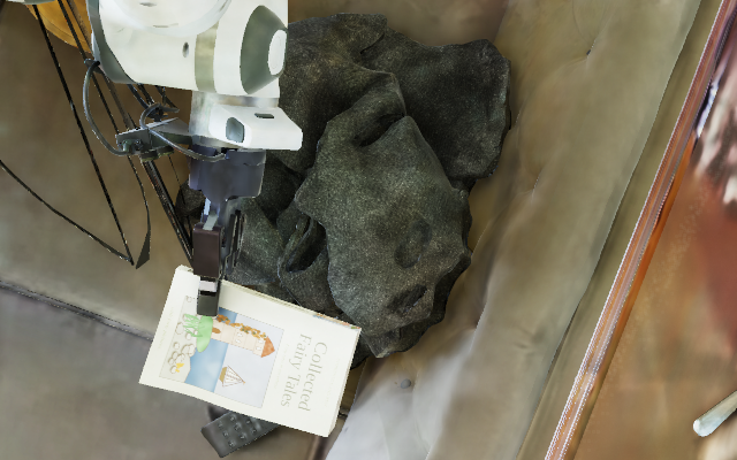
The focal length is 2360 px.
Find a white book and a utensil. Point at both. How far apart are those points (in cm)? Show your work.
White book: at (215, 365), depth ≈ 242.5 cm
Utensil: at (706, 421), depth ≈ 211.8 cm
Difference in the image plane ≈ 46.1 cm
Depth difference = 242.5 - 211.8 = 30.7 cm
Straight-line distance = √(difference in the image plane² + depth difference²) = √(46.1² + 30.7²) = 55.4 cm
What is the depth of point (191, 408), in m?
2.761
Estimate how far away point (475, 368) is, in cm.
247.8
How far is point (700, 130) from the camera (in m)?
2.153
